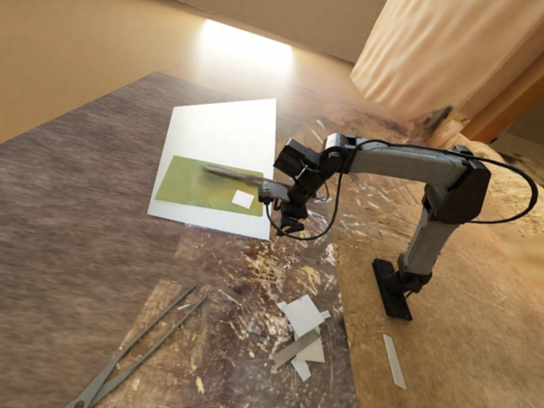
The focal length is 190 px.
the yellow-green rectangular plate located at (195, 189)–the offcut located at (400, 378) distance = 825mm
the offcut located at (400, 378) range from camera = 491mm
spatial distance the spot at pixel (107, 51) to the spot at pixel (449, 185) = 2145mm
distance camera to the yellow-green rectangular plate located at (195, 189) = 711mm
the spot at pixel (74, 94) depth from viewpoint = 926mm
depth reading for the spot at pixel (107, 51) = 1403mm
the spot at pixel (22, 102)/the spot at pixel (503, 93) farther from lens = the spot at pixel (503, 93)
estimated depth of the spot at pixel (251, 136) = 1119mm
